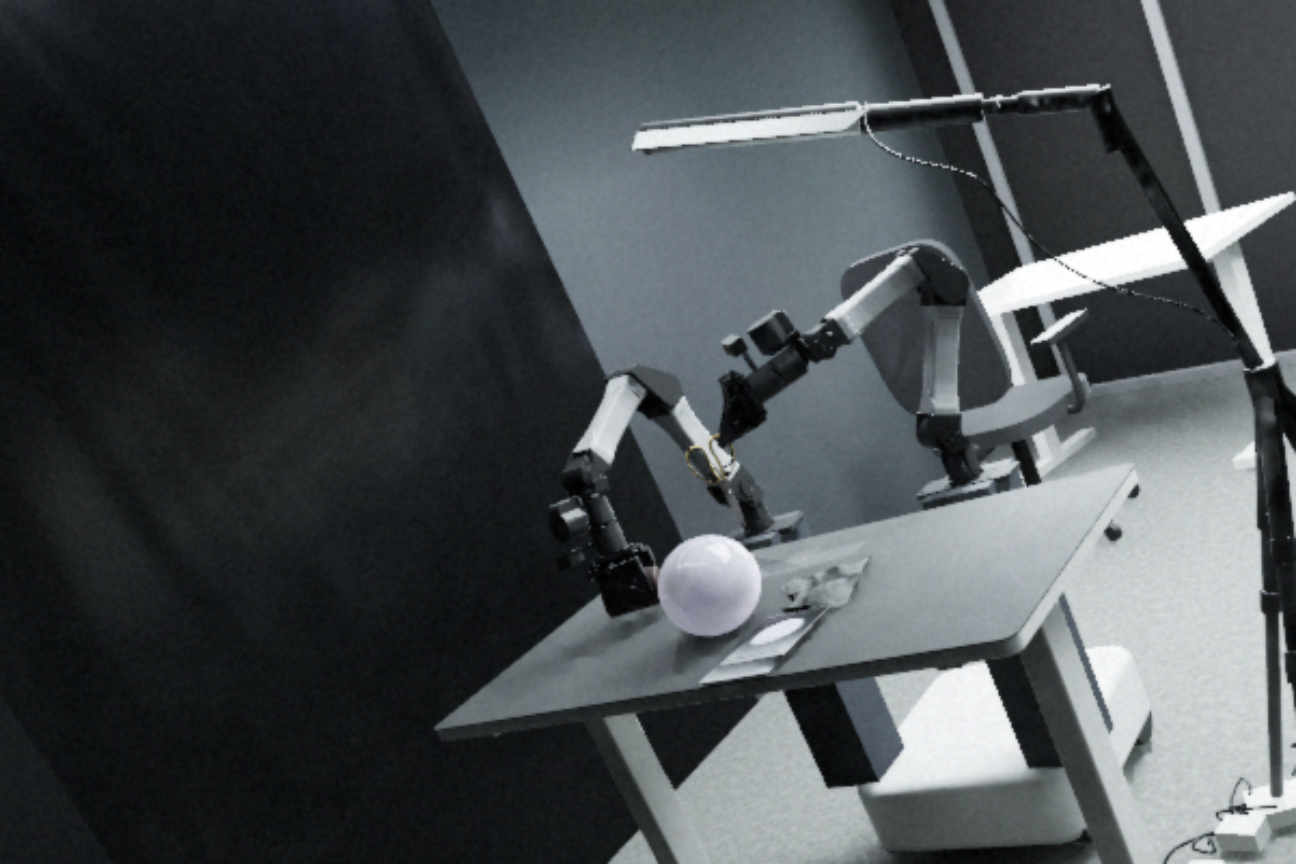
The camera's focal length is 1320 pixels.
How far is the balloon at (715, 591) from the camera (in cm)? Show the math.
Real span ~ 16.7 cm
Edge pixels: (683, 543), (739, 626)
Span in pixels = sqrt((739 - 683)**2 + (626 - 543)**2) = 100 px
Distance = focal length * real span / span in pixels = 1320 * 16.7 / 100 = 220.4 cm
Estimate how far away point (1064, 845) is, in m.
2.778
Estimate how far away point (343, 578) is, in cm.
307.5
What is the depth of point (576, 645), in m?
2.541
